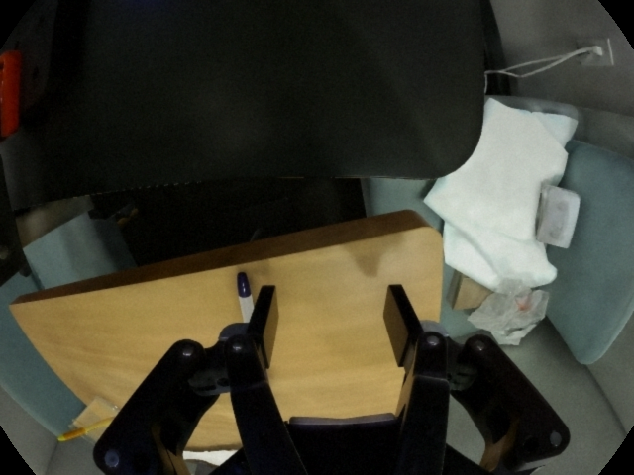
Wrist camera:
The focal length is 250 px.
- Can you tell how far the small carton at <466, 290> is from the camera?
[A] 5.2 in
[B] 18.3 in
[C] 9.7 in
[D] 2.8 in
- [B] 18.3 in
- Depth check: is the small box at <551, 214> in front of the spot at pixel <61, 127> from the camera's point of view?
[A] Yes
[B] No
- [B] No
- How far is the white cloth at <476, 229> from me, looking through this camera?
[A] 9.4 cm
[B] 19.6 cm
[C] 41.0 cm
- [C] 41.0 cm
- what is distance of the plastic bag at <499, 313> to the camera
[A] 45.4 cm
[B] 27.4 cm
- [A] 45.4 cm
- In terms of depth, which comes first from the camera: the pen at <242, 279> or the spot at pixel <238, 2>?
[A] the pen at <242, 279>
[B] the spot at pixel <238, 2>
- [B] the spot at pixel <238, 2>
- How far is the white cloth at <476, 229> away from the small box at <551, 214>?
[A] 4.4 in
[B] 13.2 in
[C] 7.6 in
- [C] 7.6 in
